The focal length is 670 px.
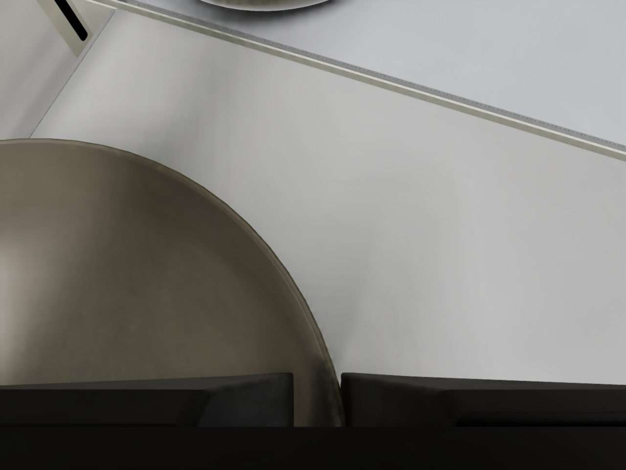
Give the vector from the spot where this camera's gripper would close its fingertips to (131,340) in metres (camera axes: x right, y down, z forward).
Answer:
(-0.040, -0.008, 0.027)

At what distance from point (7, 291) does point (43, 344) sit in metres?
0.01

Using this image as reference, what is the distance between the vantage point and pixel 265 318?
123 mm

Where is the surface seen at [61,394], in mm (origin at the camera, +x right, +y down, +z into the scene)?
(-15, 10, 41)

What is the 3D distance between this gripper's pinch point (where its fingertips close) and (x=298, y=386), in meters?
0.006

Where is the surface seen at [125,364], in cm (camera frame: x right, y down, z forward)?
(-4.0, 2.8, 14.3)

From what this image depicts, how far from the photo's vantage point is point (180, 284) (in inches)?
5.34

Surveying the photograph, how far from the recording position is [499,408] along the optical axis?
39 millimetres

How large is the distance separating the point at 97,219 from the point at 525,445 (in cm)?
11.6

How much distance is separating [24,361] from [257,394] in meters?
0.10

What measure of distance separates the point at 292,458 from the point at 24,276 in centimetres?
12.5

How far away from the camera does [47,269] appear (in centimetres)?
14.3

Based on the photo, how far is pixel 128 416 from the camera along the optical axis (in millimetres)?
38

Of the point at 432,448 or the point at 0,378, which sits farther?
the point at 0,378

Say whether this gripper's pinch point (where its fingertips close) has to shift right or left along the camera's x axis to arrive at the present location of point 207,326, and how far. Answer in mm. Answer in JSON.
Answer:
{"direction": "left", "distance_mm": 22}

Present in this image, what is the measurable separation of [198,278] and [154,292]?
0.041ft

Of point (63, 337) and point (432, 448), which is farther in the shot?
point (63, 337)

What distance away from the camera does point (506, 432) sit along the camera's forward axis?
36 mm

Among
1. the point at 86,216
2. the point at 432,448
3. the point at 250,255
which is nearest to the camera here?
the point at 432,448

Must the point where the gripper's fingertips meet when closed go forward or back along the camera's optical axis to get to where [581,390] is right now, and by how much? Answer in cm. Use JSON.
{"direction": "back", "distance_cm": 7.4}

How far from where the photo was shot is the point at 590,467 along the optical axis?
3.4cm

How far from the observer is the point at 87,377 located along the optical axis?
14.5 cm

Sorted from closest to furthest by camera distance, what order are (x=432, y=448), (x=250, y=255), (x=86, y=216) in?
(x=432, y=448)
(x=250, y=255)
(x=86, y=216)

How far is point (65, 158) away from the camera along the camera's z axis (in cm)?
12.3

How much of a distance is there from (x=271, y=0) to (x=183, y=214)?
99 millimetres

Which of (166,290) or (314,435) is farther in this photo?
(166,290)

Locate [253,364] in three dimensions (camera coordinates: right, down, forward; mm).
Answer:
(-11, 25, 128)
